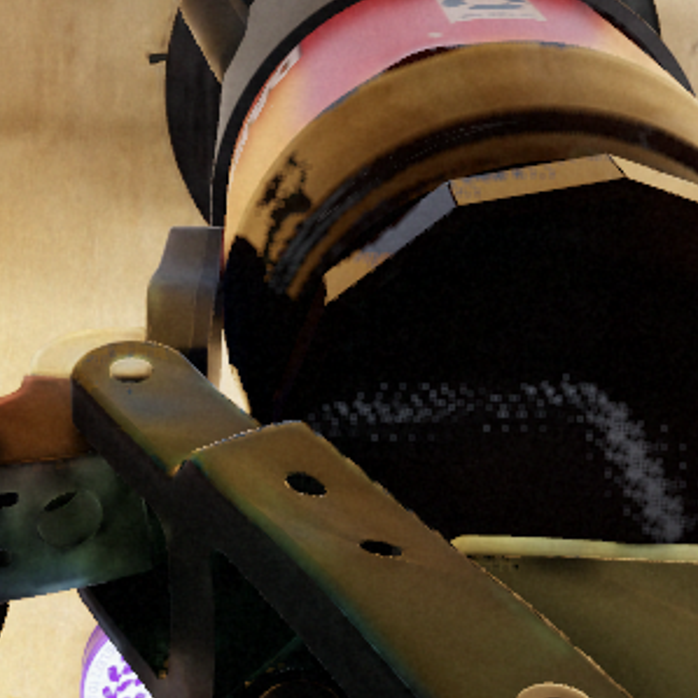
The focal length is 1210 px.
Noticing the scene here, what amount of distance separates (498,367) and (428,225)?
0.88 inches

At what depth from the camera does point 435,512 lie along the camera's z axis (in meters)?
0.139

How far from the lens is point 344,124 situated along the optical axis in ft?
0.455

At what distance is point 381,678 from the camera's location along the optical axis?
0.253 feet

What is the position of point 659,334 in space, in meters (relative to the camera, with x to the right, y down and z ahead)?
(0.032, -0.002, 0.130)

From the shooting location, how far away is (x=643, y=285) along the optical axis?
127mm

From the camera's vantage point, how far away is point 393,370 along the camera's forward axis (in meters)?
0.130

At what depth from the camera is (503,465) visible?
0.136 metres

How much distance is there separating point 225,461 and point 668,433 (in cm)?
6.1

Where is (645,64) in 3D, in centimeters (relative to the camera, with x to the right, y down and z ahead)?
(3.6, -3.5, 14.8)

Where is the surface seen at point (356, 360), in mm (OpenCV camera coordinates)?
(1, 1, 129)

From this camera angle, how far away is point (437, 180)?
0.126 meters

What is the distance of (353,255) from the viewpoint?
0.401ft

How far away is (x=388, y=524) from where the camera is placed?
88 mm
